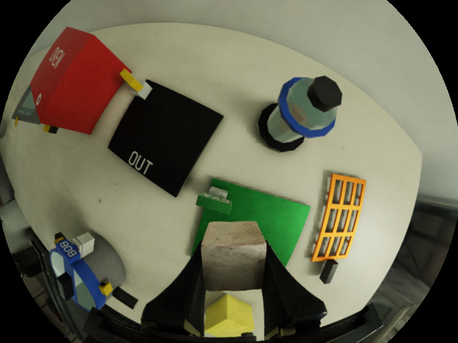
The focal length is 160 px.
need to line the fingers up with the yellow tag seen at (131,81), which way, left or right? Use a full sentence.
For alignment with the yellow tag seen at (131,81), the direction of travel is left.

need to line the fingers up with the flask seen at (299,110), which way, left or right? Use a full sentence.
For alignment with the flask seen at (299,110), the direction of travel is right.

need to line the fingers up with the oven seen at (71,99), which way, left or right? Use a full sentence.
For alignment with the oven seen at (71,99), the direction of travel is left.

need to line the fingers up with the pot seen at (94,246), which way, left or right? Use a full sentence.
For alignment with the pot seen at (94,246), the direction of travel is left.

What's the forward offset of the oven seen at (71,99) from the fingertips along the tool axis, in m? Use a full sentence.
The forward offset of the oven seen at (71,99) from the gripper's fingertips along the gripper's axis is 0.087 m.

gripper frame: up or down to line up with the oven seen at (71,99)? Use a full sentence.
In gripper coordinates, the vertical direction toward the oven seen at (71,99) is up.

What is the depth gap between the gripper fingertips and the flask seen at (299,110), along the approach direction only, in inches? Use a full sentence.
In the gripper's forward direction, the gap from the tips to the flask seen at (299,110) measures 1.6 in.

